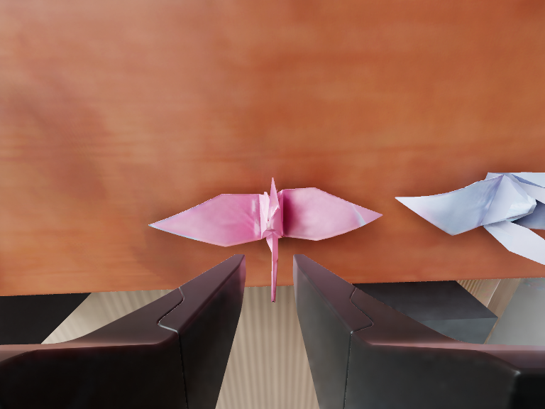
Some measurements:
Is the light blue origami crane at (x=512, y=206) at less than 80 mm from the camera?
no
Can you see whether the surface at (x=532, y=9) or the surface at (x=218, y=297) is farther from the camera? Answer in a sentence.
Of the surface at (x=532, y=9) and the surface at (x=218, y=297), the one sitting further away is the surface at (x=532, y=9).
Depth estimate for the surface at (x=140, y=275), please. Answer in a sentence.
Along the camera's viewing axis, the surface at (x=140, y=275) is 155 mm out.
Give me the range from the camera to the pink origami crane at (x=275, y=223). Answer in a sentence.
The distance from the camera to the pink origami crane at (x=275, y=223) is 116 mm.
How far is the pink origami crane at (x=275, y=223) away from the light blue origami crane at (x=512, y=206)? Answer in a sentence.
The pink origami crane at (x=275, y=223) and the light blue origami crane at (x=512, y=206) sit about 135 mm from each other.
